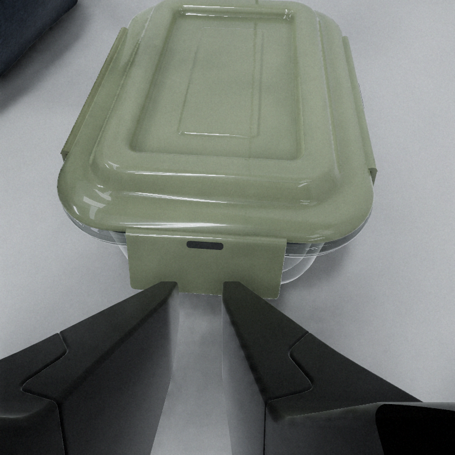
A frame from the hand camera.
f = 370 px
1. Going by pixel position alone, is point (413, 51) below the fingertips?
No
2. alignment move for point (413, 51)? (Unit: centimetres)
right 13.8; up 9.2
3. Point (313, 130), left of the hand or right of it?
right
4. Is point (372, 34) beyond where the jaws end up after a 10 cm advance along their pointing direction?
Yes
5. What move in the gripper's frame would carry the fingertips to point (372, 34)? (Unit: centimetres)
right 11.4; up 10.7; forward 22.1
